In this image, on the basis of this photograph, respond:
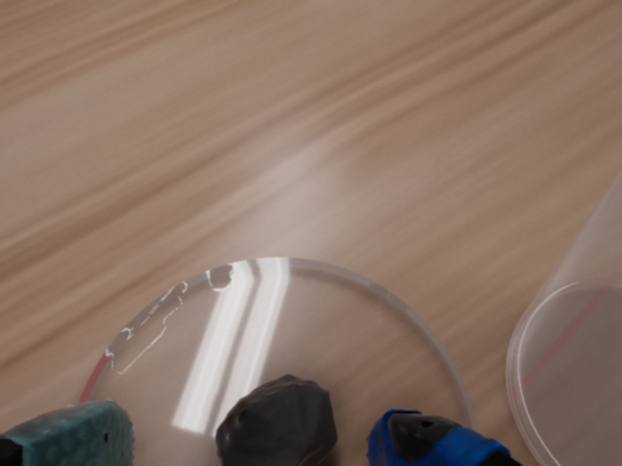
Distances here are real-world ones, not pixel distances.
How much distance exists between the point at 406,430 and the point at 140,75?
0.510 feet

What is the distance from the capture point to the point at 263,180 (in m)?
0.170

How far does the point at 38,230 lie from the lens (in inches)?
6.30

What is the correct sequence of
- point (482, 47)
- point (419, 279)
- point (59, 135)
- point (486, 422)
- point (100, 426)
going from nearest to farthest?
point (100, 426) < point (486, 422) < point (419, 279) < point (59, 135) < point (482, 47)

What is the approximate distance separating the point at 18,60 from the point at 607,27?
8.49 inches

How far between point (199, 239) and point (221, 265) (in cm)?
1.1

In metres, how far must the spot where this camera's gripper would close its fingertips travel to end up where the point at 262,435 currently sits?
0.007

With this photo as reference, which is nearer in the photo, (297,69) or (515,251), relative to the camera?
(515,251)

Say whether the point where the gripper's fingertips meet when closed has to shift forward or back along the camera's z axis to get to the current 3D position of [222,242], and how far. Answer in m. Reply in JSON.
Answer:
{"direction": "forward", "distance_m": 0.050}

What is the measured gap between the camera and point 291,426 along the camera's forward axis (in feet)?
0.376

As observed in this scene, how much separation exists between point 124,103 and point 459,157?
0.366 ft

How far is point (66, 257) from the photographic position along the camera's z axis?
155 mm

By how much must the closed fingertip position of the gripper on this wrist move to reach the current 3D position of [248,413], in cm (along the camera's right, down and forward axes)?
(-0.3, -0.1, 0.6)

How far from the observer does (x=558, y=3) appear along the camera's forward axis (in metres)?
0.216

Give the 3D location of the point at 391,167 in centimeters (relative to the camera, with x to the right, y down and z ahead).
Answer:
(2.5, -2.0, 17.3)

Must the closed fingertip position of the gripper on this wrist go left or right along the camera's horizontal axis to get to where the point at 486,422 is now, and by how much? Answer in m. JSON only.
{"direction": "right", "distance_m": 0.052}

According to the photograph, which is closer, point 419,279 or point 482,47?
point 419,279

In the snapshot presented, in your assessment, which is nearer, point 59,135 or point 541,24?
point 59,135

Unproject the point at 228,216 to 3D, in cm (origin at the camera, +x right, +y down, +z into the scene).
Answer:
(-2.4, -0.5, 16.3)

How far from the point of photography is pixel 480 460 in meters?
0.077

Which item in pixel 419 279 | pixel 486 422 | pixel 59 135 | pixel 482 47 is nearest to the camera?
pixel 486 422

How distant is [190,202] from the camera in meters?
0.165

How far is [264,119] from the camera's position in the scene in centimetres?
18.3

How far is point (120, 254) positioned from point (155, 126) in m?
0.048

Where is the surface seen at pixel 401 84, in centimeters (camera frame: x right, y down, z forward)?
(3.1, -5.1, 19.2)

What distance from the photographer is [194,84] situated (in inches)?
7.54

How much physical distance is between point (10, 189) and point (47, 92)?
0.134 ft
